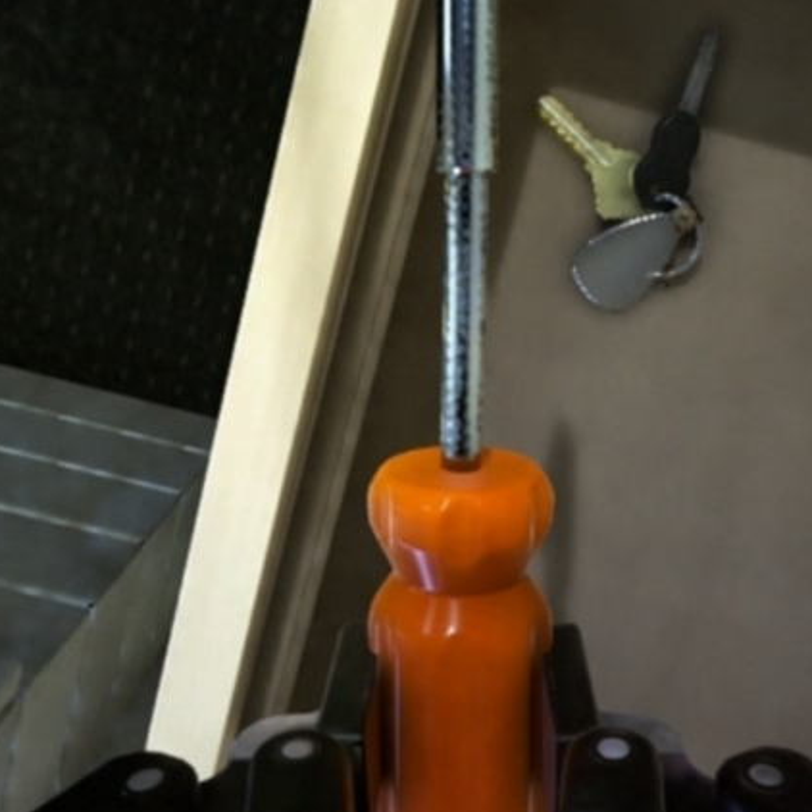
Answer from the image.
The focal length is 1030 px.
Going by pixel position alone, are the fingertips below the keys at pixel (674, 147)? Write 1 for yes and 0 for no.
1
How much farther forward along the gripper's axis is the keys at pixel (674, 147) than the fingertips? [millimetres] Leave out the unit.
174
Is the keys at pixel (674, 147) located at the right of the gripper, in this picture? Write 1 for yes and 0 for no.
1
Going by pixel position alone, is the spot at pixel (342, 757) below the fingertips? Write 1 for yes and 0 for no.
1
